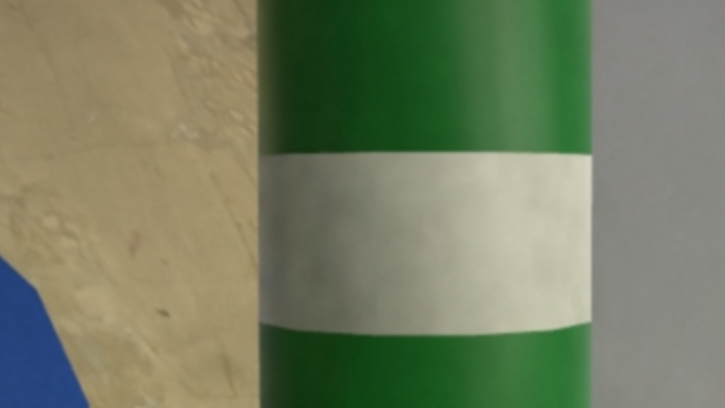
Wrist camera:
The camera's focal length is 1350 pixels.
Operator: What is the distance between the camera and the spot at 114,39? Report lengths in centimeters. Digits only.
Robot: 67.3
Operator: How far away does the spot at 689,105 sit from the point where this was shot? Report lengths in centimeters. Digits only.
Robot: 62.6
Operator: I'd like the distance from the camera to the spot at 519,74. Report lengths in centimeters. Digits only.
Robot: 14.9
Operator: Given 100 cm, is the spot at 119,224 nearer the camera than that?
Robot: Yes.
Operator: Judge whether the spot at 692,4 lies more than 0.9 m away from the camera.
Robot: No.
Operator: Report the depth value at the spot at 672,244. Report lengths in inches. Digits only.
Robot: 24.9
